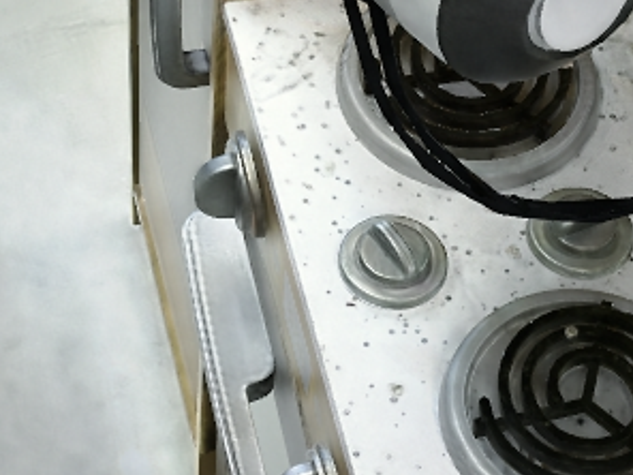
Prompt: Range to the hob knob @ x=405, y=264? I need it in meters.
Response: 1.21 m

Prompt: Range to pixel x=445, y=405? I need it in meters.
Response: 1.17 m

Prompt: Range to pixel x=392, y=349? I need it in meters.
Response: 1.20 m

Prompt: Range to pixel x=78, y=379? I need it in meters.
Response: 1.85 m

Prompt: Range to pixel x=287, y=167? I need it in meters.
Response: 1.26 m

